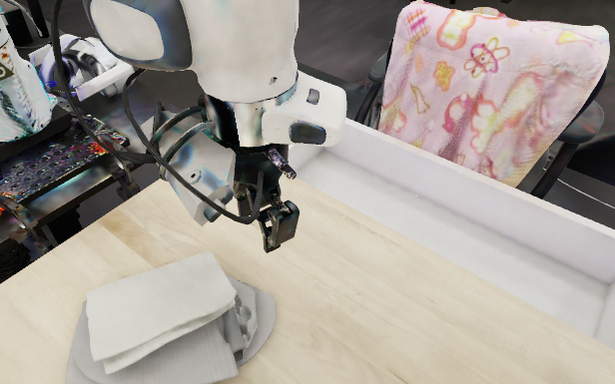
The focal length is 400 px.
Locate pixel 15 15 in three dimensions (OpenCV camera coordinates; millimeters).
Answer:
(-728, -438, 935)

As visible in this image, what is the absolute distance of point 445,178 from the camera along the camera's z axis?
0.96m

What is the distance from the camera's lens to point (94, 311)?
47.8 cm

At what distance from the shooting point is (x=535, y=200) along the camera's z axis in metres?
0.89

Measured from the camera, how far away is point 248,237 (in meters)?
0.65

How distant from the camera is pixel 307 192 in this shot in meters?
0.75

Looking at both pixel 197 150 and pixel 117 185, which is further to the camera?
pixel 117 185

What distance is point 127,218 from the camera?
0.65 m

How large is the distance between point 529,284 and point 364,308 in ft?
1.51

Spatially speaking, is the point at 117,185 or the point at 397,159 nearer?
the point at 397,159

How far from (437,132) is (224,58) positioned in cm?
87.0

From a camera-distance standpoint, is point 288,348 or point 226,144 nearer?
point 226,144

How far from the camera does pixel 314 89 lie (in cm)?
37.3

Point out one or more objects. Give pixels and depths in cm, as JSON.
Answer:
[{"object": "white towel", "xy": [198, 279], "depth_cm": 51.0}]

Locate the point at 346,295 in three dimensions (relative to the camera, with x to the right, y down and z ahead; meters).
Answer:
(0.055, 0.158, 0.594)

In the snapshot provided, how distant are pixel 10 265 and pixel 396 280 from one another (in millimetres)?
652

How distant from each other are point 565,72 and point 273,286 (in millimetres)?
763

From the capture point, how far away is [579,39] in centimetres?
90.7
